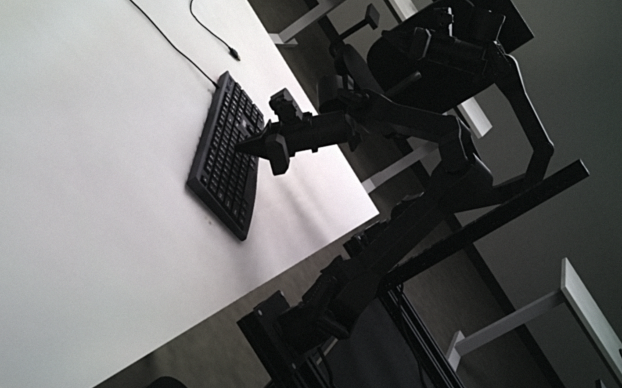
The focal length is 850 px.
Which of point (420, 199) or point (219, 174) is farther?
point (219, 174)

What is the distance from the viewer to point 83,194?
109.3 centimetres

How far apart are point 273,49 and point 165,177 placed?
3.003 feet

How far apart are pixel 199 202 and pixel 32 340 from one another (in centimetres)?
50.7

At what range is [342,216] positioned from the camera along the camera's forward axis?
189.4 centimetres

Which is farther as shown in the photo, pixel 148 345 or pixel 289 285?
pixel 289 285

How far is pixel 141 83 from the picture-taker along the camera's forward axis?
4.618ft

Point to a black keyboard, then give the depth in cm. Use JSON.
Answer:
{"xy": [227, 120], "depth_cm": 156.2}

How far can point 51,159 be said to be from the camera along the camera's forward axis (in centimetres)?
107.5

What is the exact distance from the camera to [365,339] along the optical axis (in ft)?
5.415

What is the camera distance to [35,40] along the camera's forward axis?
3.926ft

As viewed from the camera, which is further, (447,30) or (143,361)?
(143,361)

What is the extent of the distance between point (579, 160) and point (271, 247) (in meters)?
0.551

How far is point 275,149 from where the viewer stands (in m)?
1.394

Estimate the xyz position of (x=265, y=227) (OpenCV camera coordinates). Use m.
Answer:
(-0.082, 0.060, 1.509)

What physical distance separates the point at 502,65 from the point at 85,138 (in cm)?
87.8

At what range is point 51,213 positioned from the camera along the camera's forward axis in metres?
1.016

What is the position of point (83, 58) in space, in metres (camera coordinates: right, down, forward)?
(-0.346, -0.206, 1.287)
